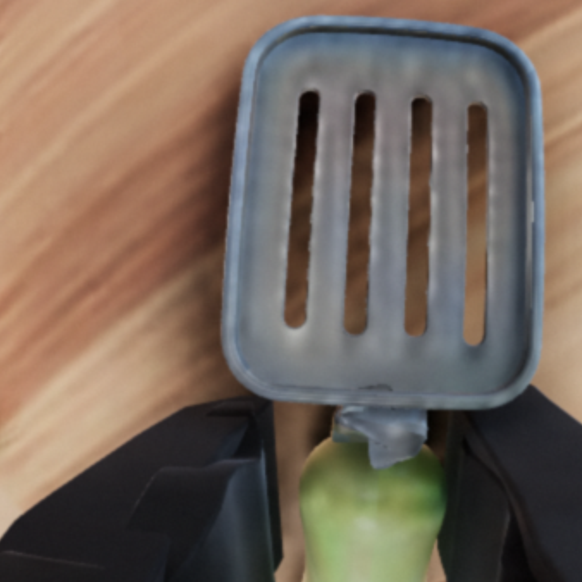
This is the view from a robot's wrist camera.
Question: Between point column 359, row 434 and point column 100, row 565, which is further from where the shot was taken?
Answer: point column 359, row 434

Question: How far is point column 30, row 235 from me, looking through this camera?
Answer: 0.071 m

Question: Estimate how far from the lens point column 321, row 501 is.
Answer: 0.058 m

Question: Between point column 359, row 434 and point column 69, row 200, how far is it?
Answer: 0.048 m

Question: Tell me if point column 424, row 266 is beyond 0.1 m from the camera.
Answer: no

